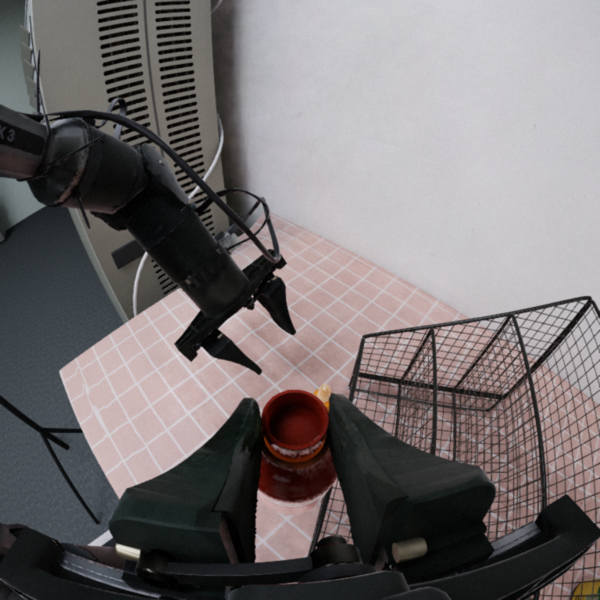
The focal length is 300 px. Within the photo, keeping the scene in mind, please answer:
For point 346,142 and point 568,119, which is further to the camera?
point 346,142

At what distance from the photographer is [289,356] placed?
17.14 inches

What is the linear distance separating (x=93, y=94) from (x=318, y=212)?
0.513 meters

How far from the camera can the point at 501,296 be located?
1.401 ft

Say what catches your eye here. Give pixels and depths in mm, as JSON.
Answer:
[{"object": "black wire container", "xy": [451, 390], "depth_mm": 344}]

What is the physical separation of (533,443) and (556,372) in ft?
0.554

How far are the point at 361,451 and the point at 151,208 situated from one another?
224 mm

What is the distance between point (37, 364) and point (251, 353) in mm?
1620

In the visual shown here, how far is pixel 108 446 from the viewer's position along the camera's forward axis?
315 mm

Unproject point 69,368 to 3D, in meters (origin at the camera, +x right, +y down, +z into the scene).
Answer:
(-0.397, 0.118, 0.395)

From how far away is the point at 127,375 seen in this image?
1.307 feet

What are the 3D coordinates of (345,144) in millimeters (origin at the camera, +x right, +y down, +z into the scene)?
(83, -284, 486)

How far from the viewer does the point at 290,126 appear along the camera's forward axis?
1.785 feet

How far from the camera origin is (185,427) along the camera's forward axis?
0.349 metres

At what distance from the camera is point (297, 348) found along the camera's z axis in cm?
44.8

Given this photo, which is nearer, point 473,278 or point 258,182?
point 473,278

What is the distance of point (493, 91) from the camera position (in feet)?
0.879

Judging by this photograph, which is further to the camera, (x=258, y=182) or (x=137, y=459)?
(x=258, y=182)
